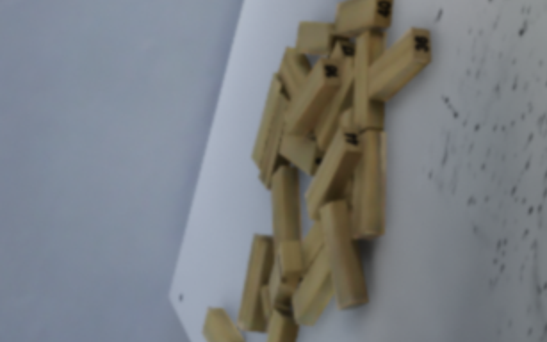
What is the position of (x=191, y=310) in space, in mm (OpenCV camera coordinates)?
(-49, 84, 1230)

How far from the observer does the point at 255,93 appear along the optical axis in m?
1.169

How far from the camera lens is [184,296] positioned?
1.246 m

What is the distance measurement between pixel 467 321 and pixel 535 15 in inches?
5.30

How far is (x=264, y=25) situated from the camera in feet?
3.835

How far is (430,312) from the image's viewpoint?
0.919m

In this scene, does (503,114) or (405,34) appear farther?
(405,34)

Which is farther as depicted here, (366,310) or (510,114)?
(366,310)

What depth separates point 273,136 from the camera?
110.6 centimetres

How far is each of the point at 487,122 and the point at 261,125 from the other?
25.8 centimetres

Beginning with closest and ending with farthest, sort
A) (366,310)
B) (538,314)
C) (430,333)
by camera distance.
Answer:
1. (538,314)
2. (430,333)
3. (366,310)

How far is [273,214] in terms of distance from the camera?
3.580 ft

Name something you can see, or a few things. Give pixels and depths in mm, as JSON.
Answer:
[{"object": "light block", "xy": [309, 41], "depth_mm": 1073}]

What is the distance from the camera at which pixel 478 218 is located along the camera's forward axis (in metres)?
0.885

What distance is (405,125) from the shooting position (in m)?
0.968

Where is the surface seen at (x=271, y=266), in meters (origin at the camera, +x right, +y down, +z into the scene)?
(-0.001, 0.051, 1.093)

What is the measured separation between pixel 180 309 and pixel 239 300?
0.104 metres

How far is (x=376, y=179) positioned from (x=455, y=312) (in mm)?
107
